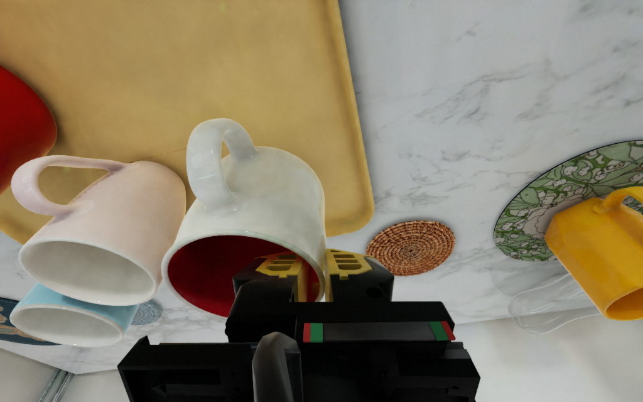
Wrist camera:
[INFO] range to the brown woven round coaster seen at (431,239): 33.1 cm.
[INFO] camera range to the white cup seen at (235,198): 13.0 cm.
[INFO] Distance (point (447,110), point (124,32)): 23.8 cm.
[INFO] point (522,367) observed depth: 44.6 cm.
